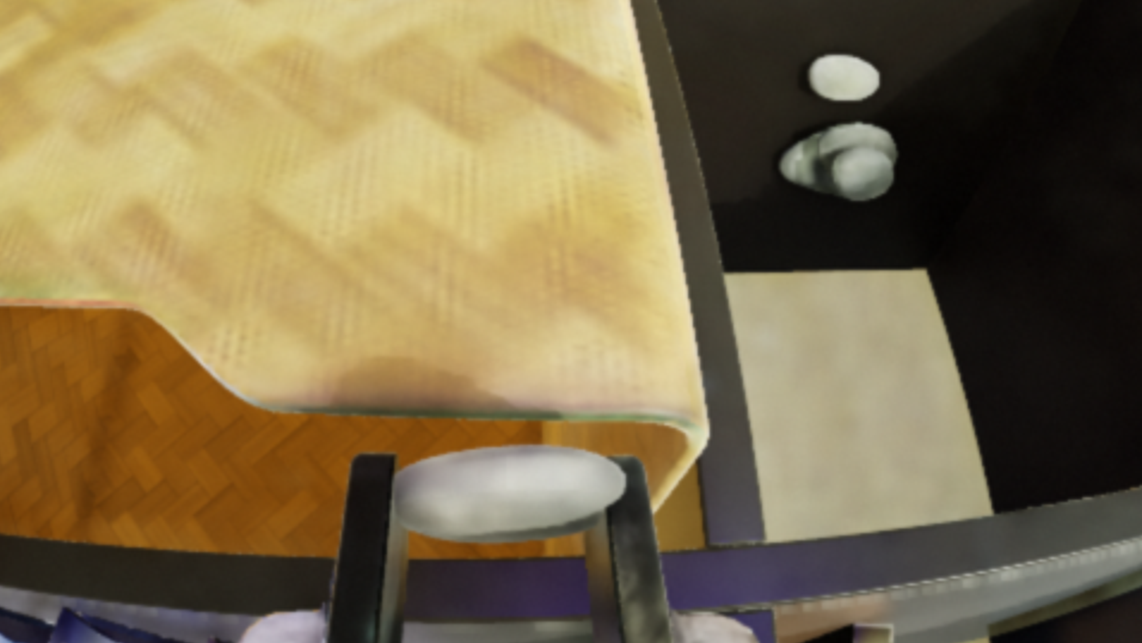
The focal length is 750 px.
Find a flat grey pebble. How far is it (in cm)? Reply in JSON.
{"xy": [538, 510], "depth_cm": 9.7}
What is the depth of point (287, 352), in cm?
12.8
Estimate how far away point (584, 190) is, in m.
0.15
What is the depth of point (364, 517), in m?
0.10
